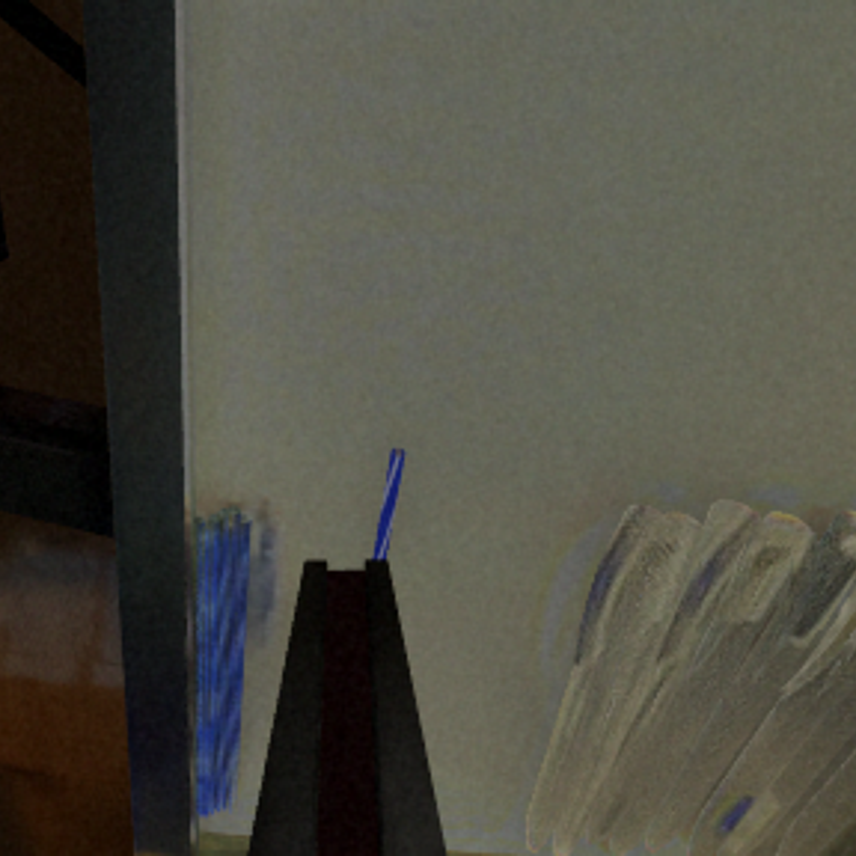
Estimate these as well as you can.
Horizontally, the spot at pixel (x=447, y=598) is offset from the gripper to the right.
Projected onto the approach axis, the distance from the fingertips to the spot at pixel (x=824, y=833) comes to 3.6 centimetres.
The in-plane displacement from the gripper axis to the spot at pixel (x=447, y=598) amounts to 2.5 centimetres right and 3.0 centimetres down.
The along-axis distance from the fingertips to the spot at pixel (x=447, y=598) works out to 4.4 centimetres.
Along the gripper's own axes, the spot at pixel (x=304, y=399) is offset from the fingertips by 0.8 centimetres left, 2.3 centimetres up and 3.9 centimetres forward.
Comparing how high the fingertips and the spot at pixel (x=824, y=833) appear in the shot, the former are higher.
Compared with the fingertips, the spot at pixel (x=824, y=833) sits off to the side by 13.5 centimetres right.
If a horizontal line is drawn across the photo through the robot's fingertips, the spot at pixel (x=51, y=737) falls below it.
